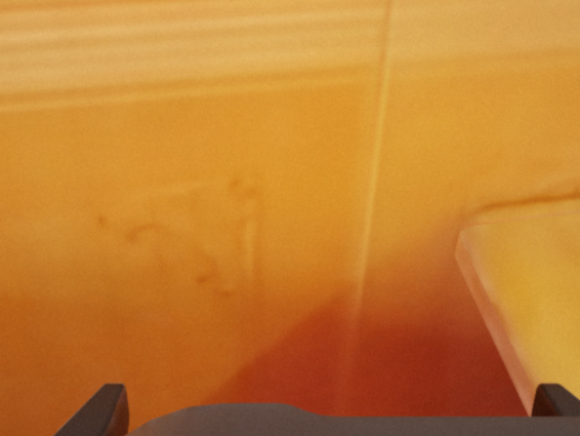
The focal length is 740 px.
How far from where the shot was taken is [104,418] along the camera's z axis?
13.7cm

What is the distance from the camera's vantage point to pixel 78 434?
0.132m

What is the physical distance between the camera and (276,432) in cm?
4.1

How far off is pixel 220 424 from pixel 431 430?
1.2cm

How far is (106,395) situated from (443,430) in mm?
115

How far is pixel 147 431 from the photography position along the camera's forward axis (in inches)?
1.71

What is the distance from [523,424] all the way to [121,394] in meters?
0.117

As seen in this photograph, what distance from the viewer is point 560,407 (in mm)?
142

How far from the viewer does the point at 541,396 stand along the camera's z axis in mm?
150

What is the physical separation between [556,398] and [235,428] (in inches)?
4.70

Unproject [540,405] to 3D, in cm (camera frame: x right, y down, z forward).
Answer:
(5.1, 3.8, 15.0)

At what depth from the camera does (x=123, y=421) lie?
0.149m

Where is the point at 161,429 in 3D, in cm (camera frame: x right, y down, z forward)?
(-0.7, 1.2, 4.3)

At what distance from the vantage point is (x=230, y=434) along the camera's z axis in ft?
0.134

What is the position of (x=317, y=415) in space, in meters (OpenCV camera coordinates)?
(0.002, 0.012, 0.043)

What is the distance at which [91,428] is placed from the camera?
13.4 cm
